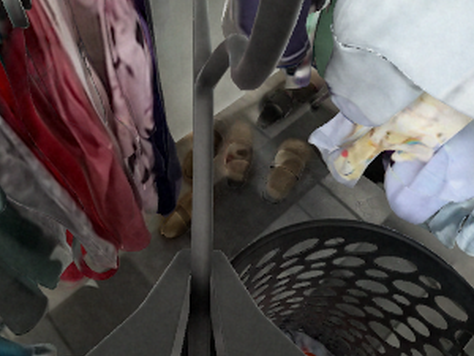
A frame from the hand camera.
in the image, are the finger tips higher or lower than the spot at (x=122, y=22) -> lower
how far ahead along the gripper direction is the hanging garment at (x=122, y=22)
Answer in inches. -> 15.3 inches
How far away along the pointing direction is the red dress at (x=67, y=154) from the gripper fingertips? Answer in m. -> 0.339 meters
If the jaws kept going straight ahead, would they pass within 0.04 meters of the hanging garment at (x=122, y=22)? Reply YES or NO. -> NO
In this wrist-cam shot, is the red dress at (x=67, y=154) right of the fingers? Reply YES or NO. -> NO
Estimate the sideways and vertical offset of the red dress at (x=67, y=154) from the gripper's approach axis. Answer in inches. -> left: 5.9 inches and down: 5.6 inches
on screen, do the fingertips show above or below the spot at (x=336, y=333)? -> above
